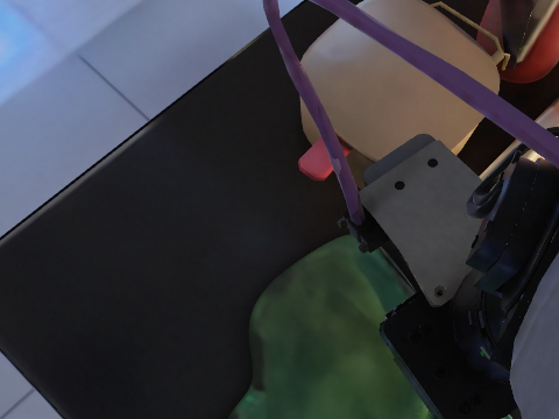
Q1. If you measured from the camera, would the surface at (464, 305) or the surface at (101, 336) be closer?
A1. The surface at (464, 305).

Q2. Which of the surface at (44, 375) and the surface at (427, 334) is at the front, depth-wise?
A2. The surface at (427, 334).

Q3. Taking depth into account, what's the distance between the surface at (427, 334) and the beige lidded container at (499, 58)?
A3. About 213 mm.

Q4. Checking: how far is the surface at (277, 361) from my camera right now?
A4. About 525 mm.

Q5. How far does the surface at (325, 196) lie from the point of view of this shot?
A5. About 571 mm.

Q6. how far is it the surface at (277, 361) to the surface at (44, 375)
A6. About 136 mm.

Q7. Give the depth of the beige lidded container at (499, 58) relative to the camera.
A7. About 540 mm.

